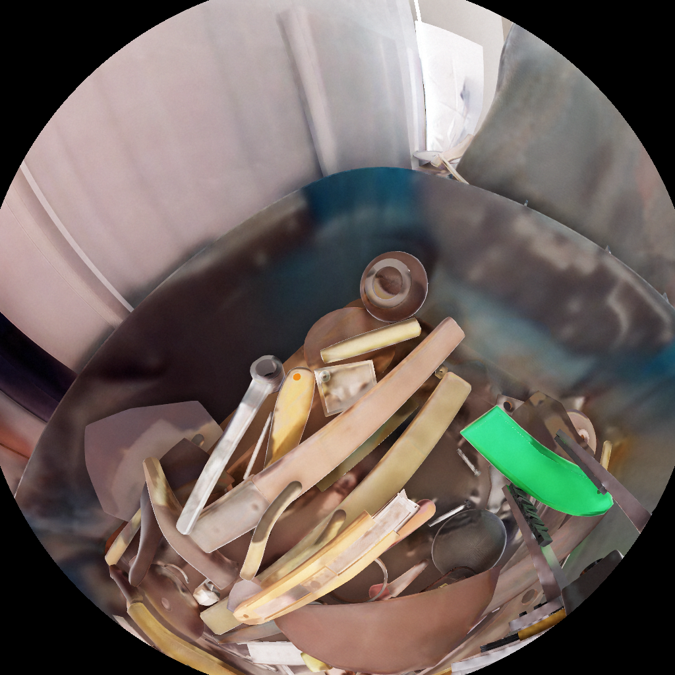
Question: depth from camera for the point at (189, 167)
A rough figure will do.
Answer: 13 cm.

Question: Of the reddish brown flat blade near (310, 615) and the brown wheel near (397, 300), which has the smaller depth?
Answer: The reddish brown flat blade.

Question: Tell me the distance from the viewpoint to the short yellow rod near (327, 355). A rough figure will do.
Answer: 21 cm.

